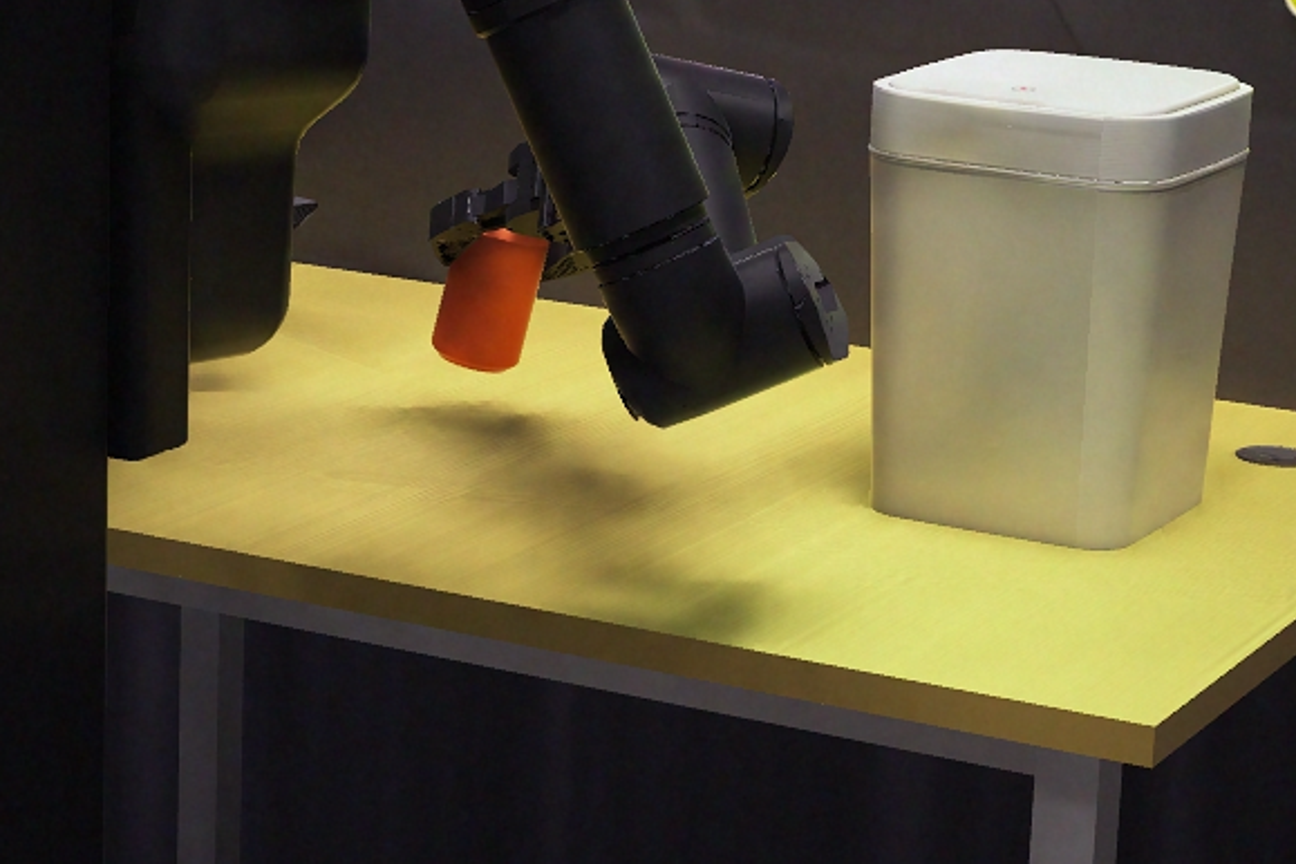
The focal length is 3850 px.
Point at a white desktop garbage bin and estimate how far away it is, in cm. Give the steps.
Position in the image: (992, 216)
Edge pixels: (1018, 539), (1067, 54)
Size in pixels = sqrt((1067 - 1018)**2 + (539 - 54)**2) = 487 px
Physical size ~ 33.8 cm
Depth = focal length * physical size / size in pixels = 3850 * 33.8 / 487 = 267.2 cm
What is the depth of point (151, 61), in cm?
216.3
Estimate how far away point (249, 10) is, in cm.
219.5
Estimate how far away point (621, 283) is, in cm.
220.6
